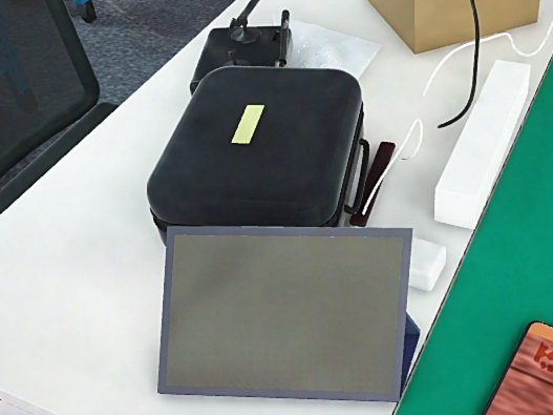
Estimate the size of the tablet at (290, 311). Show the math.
Real size ≈ 22.3 cm
Endpoints: (162, 307), (409, 315)
Apparent size = √((409 - 162)² + (315 - 307)²) = 247 px
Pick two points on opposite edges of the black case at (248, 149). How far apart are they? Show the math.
Real size ≈ 23.8 cm
Endpoints: (158, 159), (362, 138)
Apparent size = √((362 - 158)² + (159 - 138)²) = 205 px
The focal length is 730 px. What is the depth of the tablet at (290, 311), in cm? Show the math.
Depth = focal length × real size / apparent size = 730 × 22.3 / 247 = 65.9 cm
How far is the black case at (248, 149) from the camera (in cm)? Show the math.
Depth = focal length × real size / apparent size = 730 × 23.8 / 205 = 84.8 cm
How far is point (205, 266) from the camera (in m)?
0.663
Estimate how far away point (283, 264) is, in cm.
65.5
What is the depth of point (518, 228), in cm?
79.8
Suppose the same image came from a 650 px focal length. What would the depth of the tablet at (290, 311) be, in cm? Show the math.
Depth = focal length × real size / apparent size = 650 × 22.3 / 247 = 58.7 cm
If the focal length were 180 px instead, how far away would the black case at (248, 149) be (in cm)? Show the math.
Depth = focal length × real size / apparent size = 180 × 23.8 / 205 = 20.9 cm
